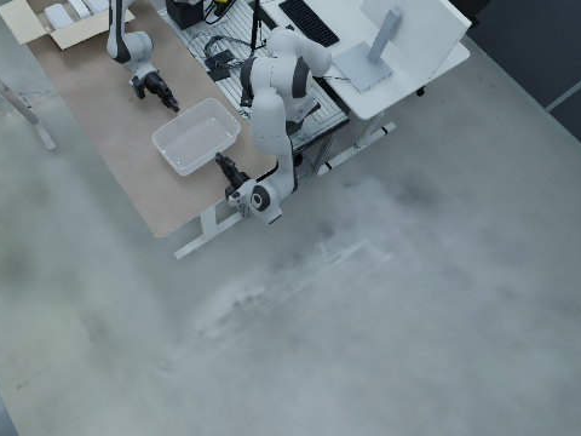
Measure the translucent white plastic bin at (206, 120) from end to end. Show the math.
Physical size ≈ 33.3 cm
Endpoints: (164, 157), (230, 113)
Size in pixels = √((230 - 164)² + (157 - 113)²) = 79 px
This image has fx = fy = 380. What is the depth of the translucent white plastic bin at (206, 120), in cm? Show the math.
Depth = focal length · physical size / size in pixels = 380 · 33.3 / 79 = 160.2 cm
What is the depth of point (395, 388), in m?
2.20
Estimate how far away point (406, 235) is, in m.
2.54
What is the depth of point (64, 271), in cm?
224.8
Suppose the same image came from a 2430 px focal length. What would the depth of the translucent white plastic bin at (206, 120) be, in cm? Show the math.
Depth = focal length · physical size / size in pixels = 2430 · 33.3 / 79 = 1024.3 cm
